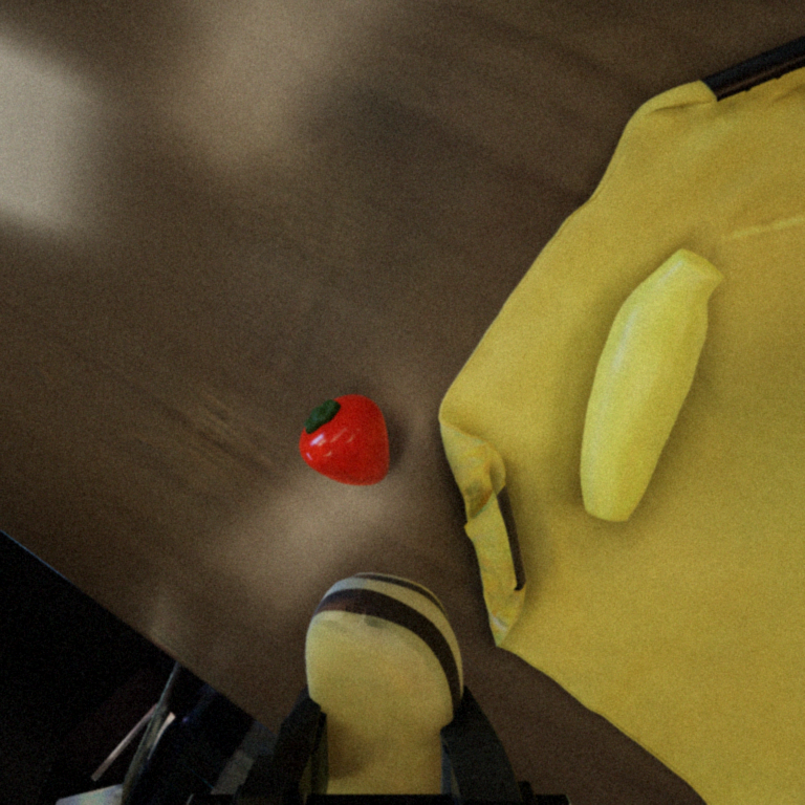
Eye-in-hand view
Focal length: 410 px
The red toy strawberry: lateral and vertical shift needed to align the TCP?
Left 18 millimeters and up 102 millimeters.
Estimate the distance from the camera to the red toy strawberry.
173 millimeters.
